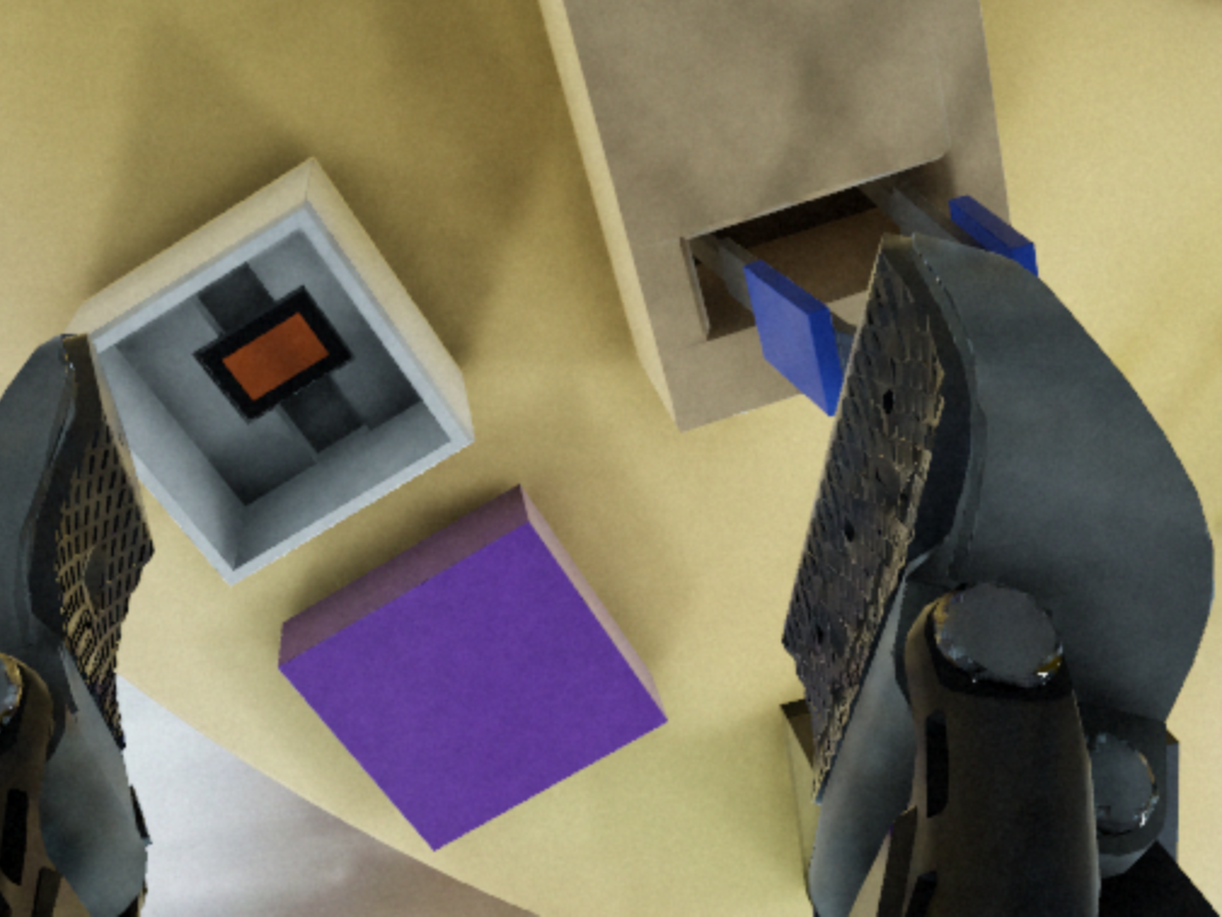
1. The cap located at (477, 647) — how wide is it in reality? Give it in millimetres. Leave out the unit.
68
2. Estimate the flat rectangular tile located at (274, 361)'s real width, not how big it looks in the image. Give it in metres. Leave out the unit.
0.026
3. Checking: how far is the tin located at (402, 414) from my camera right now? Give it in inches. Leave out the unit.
10.2
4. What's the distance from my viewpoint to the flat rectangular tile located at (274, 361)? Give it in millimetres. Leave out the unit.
251
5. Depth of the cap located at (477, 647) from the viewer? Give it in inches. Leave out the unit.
10.8
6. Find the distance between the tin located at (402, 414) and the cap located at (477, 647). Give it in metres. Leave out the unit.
0.058
